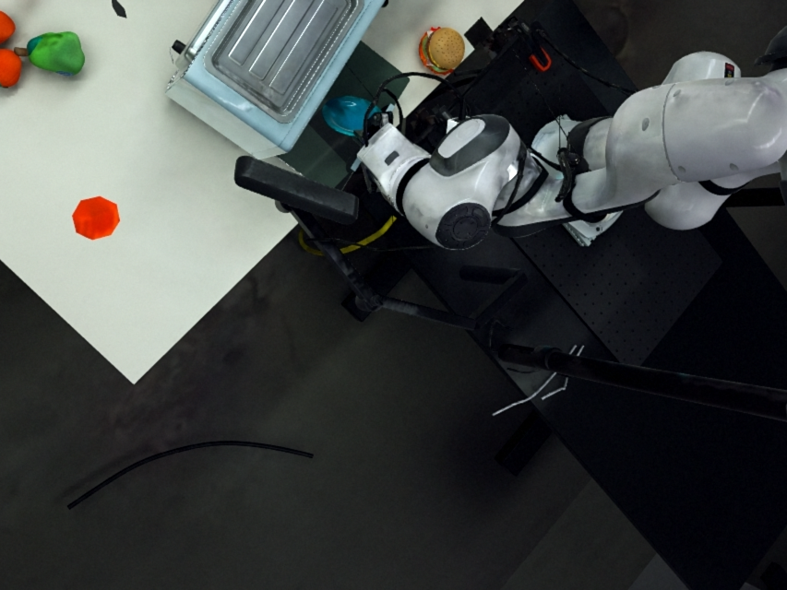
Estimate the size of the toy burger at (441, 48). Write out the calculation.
True size ≈ 7.8 cm
Edge pixels: (426, 66), (457, 31)
Size in pixels = sqrt((457 - 426)^2 + (66 - 31)^2) = 47 px
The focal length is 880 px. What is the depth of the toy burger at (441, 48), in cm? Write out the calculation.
Distance = focal length * true size / size in pixels = 880 * 7.8 / 47 = 146.0 cm
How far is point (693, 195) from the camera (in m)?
1.209
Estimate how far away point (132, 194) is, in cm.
138.4
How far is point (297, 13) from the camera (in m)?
1.258
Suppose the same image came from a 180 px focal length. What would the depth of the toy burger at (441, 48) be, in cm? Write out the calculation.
Distance = focal length * true size / size in pixels = 180 * 7.8 / 47 = 29.9 cm
